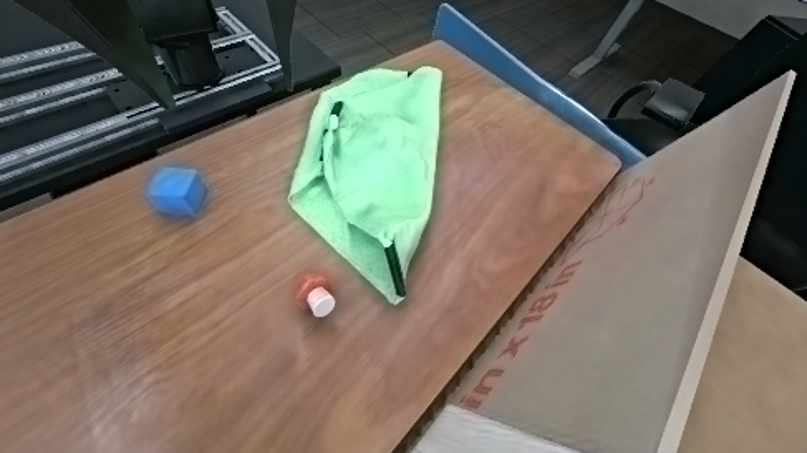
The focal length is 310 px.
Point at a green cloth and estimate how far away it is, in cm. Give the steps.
Position in the image: (391, 180)
Edge pixels: (303, 153), (432, 191)
Size in pixels = √((432 − 303)² + (191 − 153)²) = 134 px
True size ≈ 14.0 cm
Depth = focal length × true size / size in pixels = 310 × 14.0 / 134 = 32.4 cm
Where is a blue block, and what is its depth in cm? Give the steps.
Position in the image: (184, 186)
Edge pixels: (174, 213), (179, 169)
Size in pixels = √((179 − 174)² + (213 − 169)²) = 44 px
True size ≈ 3.9 cm
Depth = focal length × true size / size in pixels = 310 × 3.9 / 44 = 27.5 cm
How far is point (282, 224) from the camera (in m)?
0.28
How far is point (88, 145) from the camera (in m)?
0.36
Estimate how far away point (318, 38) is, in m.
1.80
